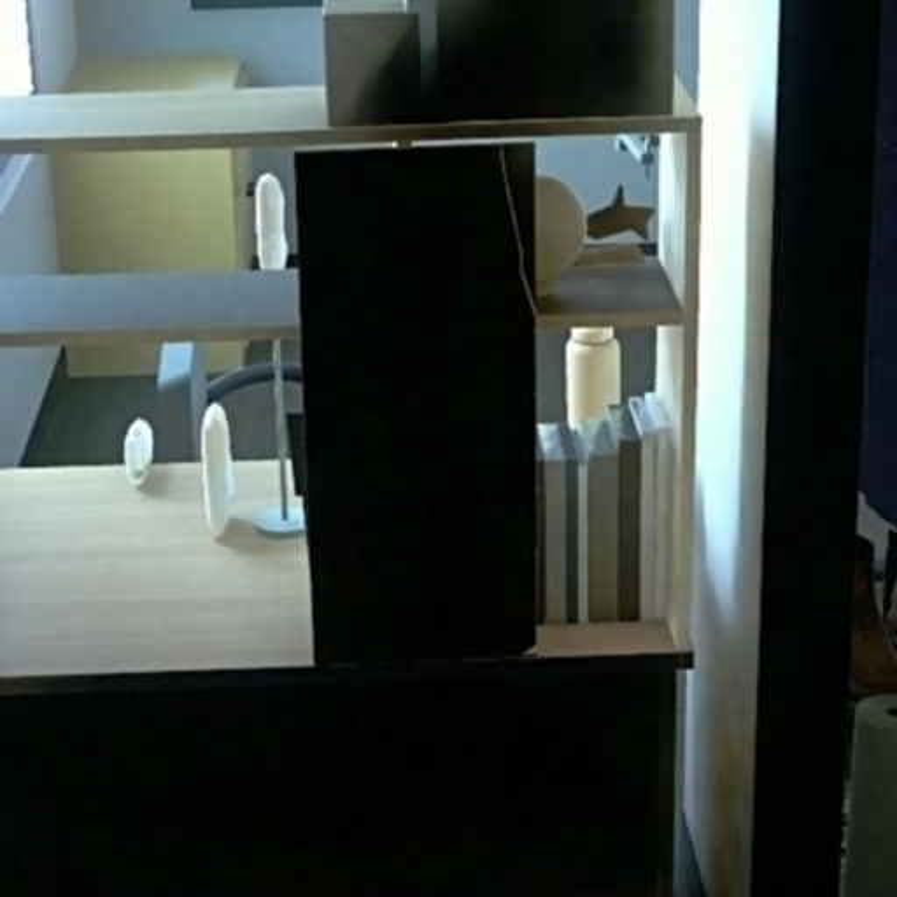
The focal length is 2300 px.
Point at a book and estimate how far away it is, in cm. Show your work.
Position in the image: (584, 536)
Edges: (578, 436), (585, 623)
Apparent size = sqrt((585 - 578)^2 + (623 - 436)^2) = 187 px
Real size: about 26.9 cm
Distance = focal length * real size / apparent size = 2300 * 26.9 / 187 = 330.9 cm
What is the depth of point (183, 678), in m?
3.198
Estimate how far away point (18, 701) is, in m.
3.231
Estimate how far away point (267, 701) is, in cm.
324.7
